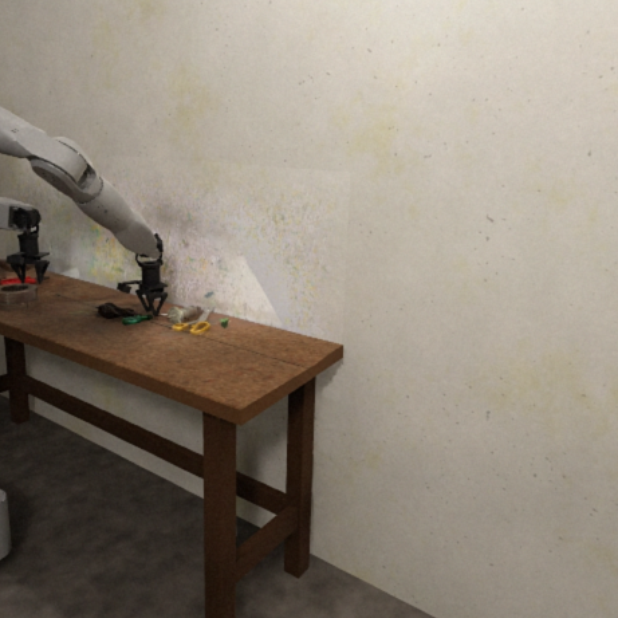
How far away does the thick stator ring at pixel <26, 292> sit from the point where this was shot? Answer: 1.92 meters
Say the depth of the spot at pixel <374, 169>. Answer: 1.53 meters
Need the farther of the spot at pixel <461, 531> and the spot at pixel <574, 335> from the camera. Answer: the spot at pixel <461, 531>
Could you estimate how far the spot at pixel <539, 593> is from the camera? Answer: 1.53 meters
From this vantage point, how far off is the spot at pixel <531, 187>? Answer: 1.30 meters
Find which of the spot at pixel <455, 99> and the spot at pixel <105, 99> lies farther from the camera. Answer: the spot at pixel <105, 99>
